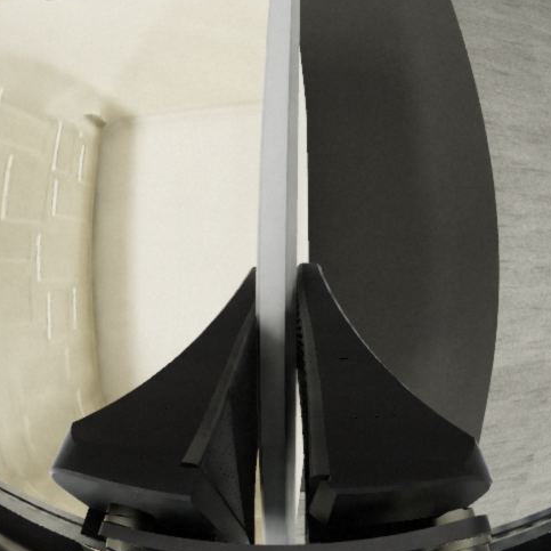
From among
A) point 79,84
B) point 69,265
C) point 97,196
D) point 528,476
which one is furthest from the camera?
point 528,476

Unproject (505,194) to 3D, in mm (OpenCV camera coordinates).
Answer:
(782, -263, 944)

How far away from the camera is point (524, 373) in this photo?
97.8 cm

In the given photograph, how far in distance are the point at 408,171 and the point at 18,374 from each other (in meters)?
0.38

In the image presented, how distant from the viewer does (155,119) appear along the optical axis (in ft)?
0.95

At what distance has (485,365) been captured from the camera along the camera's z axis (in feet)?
0.93

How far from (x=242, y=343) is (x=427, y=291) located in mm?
265

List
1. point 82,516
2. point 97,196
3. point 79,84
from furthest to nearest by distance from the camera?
1. point 97,196
2. point 79,84
3. point 82,516

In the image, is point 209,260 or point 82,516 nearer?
point 82,516

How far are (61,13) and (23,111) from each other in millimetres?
94

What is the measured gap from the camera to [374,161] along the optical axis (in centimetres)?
28.3

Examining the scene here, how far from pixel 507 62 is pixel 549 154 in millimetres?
397

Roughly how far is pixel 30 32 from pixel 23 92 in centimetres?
5.6

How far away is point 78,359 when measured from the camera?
0.28m

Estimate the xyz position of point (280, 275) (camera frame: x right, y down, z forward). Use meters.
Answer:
(0.001, 0.000, 0.071)

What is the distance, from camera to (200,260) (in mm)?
287

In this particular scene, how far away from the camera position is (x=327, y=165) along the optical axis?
0.29m

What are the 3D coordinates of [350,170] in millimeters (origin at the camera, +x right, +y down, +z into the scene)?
(67, -93, 286)

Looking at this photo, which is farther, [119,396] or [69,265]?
[119,396]

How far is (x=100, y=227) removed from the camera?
0.30 m

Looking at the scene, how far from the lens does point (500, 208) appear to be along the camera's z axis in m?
0.95

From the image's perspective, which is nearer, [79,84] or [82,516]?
[82,516]

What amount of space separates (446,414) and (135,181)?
380 millimetres
